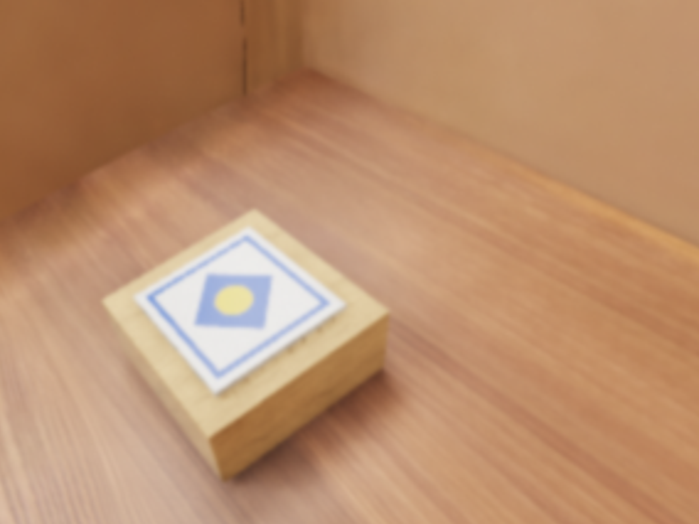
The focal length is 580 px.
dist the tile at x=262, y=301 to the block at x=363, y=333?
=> 3 inches
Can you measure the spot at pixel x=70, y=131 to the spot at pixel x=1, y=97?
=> 4 inches
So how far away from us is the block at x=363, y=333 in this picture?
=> 17 inches
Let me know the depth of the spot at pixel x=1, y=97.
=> 22 inches
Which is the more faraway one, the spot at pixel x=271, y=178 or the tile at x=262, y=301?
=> the spot at pixel x=271, y=178
